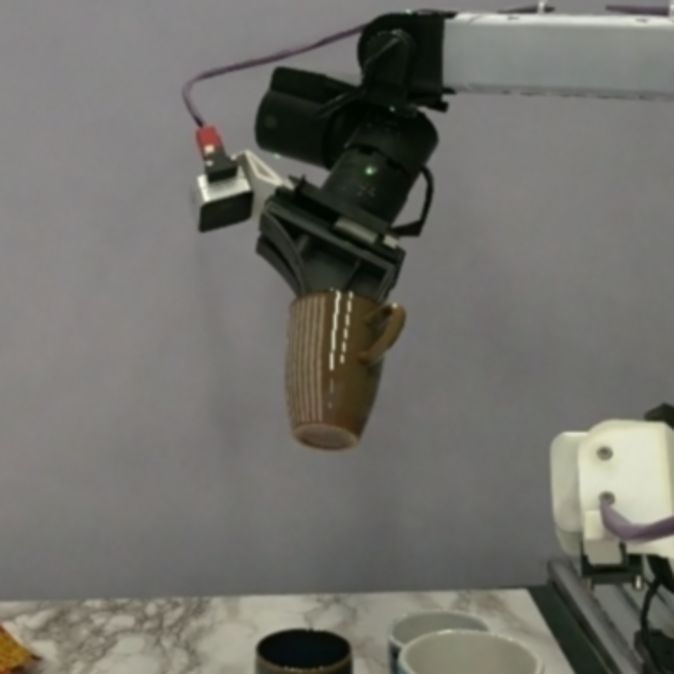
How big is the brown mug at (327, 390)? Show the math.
Real size ≈ 10.0 cm
Opposite edges: (313, 447), (352, 292)
Apparent size = √((352 − 313)² + (447 − 292)²) = 160 px
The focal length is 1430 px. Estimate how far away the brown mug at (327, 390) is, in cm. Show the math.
Distance from the camera = focal length × real size ÷ apparent size = 1430 × 10.0 ÷ 160 = 89.4 cm
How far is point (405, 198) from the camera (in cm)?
101.1
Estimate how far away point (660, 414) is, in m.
0.590
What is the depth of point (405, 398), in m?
1.254
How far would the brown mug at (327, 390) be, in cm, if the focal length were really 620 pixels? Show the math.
Distance from the camera = focal length × real size ÷ apparent size = 620 × 10.0 ÷ 160 = 38.8 cm
